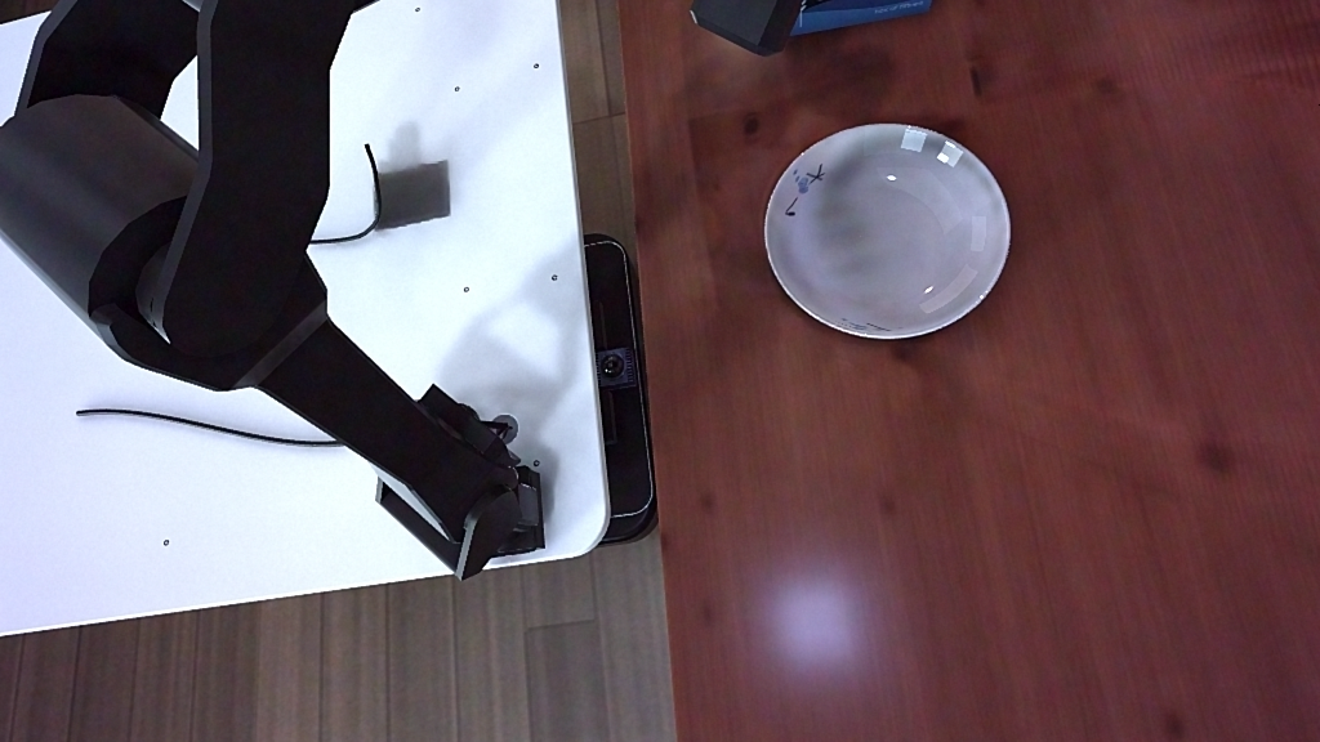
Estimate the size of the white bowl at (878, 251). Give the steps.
Actual span ≈ 17.8 cm
Opposite edges: (764, 231), (1010, 231)
Span in pixels = 1010 − 764 = 246 px
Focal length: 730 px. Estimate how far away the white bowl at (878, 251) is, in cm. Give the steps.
Depth = focal length × actual span ÷ span in pixels = 730 × 17.8 ÷ 246 = 52.8 cm
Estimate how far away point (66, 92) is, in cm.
21.1
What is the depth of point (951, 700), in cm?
48.7
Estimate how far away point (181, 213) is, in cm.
18.9
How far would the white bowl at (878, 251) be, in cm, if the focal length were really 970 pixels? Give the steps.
Depth = focal length × actual span ÷ span in pixels = 970 × 17.8 ÷ 246 = 70.2 cm
